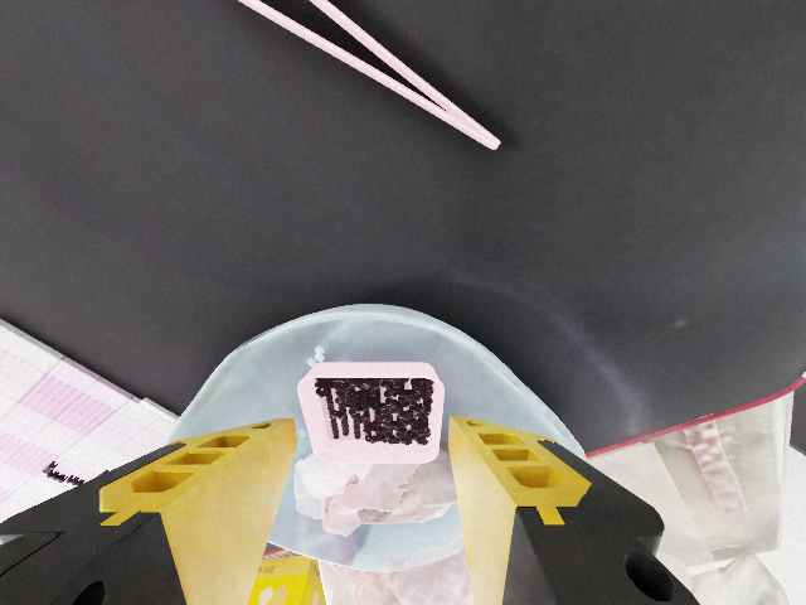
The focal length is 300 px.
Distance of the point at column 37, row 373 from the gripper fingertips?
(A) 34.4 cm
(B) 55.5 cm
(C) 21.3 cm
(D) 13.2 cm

(D) 13.2 cm

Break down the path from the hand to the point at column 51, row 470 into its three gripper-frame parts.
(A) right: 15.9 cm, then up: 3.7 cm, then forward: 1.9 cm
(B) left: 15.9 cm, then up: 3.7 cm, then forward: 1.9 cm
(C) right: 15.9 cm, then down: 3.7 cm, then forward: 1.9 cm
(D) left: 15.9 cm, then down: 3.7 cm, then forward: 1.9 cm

(D) left: 15.9 cm, then down: 3.7 cm, then forward: 1.9 cm

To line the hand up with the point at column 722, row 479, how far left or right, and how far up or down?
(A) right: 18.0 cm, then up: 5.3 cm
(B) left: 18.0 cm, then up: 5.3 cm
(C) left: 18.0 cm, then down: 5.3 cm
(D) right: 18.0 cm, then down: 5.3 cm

(D) right: 18.0 cm, then down: 5.3 cm

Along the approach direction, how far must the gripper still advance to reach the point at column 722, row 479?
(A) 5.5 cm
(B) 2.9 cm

(B) 2.9 cm

